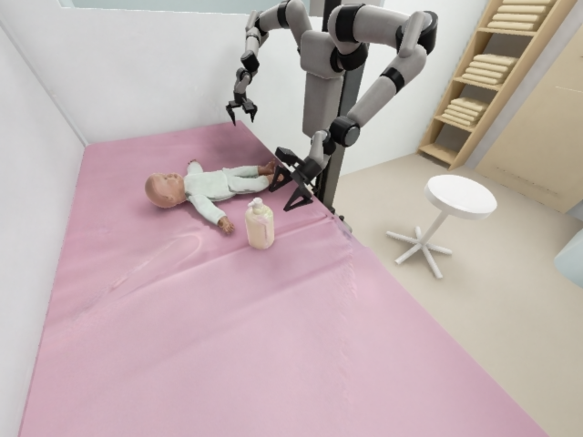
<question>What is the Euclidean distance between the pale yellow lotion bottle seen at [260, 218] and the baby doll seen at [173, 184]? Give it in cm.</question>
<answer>37.2</answer>
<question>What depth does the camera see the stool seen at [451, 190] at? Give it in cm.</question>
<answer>119.2</answer>
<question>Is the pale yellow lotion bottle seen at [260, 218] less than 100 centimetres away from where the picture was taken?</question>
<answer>Yep</answer>
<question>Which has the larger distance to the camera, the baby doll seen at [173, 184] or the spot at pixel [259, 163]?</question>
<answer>spot at pixel [259, 163]</answer>
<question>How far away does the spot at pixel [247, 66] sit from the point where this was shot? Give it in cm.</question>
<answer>88.8</answer>
